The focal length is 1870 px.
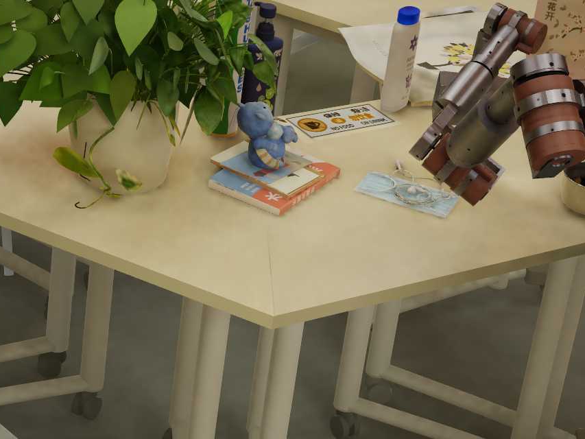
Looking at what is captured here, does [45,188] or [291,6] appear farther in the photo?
[291,6]

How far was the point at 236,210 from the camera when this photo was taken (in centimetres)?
323.0

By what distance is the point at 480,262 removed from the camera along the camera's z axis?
3.181 meters

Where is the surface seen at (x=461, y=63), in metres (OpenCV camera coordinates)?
(0.353, -0.325, 3.893)

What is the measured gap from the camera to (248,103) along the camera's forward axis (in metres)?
3.283

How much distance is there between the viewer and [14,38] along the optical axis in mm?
3084

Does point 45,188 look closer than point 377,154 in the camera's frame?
Yes

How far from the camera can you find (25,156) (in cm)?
330.4

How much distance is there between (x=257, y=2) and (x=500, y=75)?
0.665 meters

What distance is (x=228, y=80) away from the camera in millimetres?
3182

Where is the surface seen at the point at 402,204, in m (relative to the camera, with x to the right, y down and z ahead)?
(0.195, -0.027, 3.324)

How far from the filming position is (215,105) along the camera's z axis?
3.121 metres

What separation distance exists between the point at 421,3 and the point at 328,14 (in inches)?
9.67

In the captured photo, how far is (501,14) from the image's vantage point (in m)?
3.211

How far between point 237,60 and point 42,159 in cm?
42.0

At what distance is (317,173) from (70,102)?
484mm
